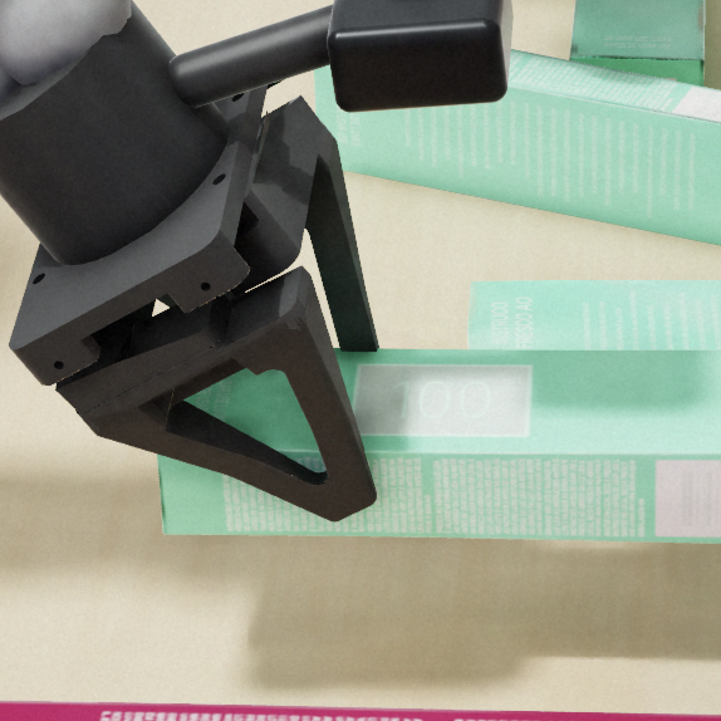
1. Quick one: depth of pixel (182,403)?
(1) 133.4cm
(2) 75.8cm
(2)
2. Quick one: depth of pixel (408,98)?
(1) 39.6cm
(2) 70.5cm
(2)
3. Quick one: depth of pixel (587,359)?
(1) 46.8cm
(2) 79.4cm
(2)
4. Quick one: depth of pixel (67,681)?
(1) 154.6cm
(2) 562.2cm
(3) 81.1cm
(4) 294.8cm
(3)
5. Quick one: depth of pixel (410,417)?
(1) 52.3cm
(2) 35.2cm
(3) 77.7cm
(3)
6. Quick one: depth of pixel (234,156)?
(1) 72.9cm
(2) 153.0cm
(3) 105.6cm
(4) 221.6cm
(1)
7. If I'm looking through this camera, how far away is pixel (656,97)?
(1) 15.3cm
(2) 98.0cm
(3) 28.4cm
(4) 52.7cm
(2)
